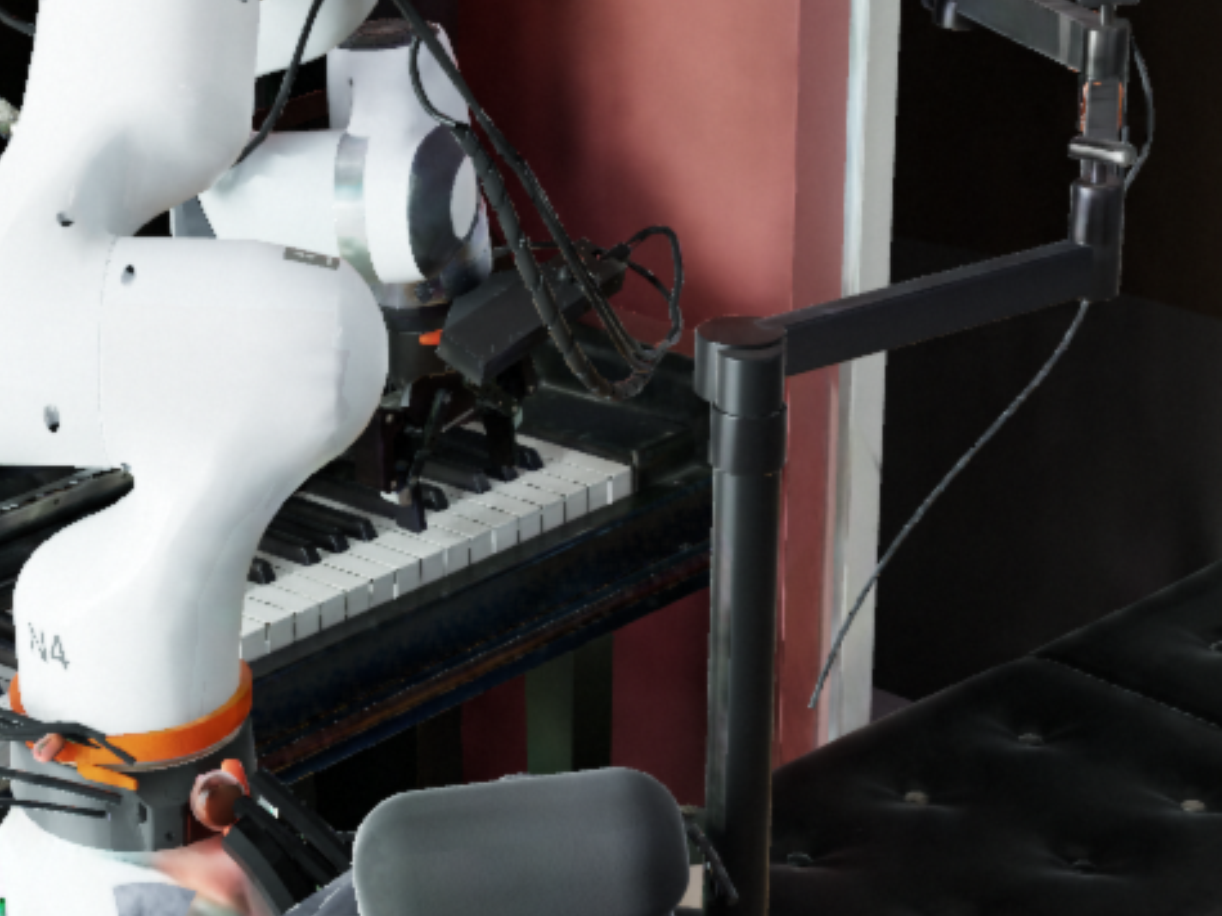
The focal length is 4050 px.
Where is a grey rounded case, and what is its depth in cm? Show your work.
Pixel: (567, 886)
Edge pixels: (352, 881), (686, 841)
Size in pixels = sqrt((686 - 352)^2 + (881 - 841)^2) = 336 px
Actual size ≈ 14.5 cm
Distance from the camera = focal length * actual size / size in pixels = 4050 * 14.5 / 336 = 174.8 cm
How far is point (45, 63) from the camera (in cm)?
196.6
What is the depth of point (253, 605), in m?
2.58
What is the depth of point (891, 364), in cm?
401.9
